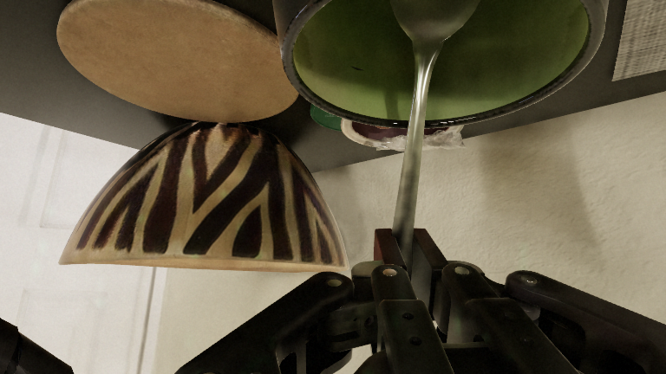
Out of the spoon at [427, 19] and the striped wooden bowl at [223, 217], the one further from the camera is the striped wooden bowl.
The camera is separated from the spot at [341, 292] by 11cm.
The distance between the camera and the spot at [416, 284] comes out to 15cm.
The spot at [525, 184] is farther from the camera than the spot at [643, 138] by 6cm.
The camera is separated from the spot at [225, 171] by 36cm.
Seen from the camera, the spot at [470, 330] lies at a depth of 10cm.
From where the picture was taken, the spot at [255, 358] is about 8cm away.
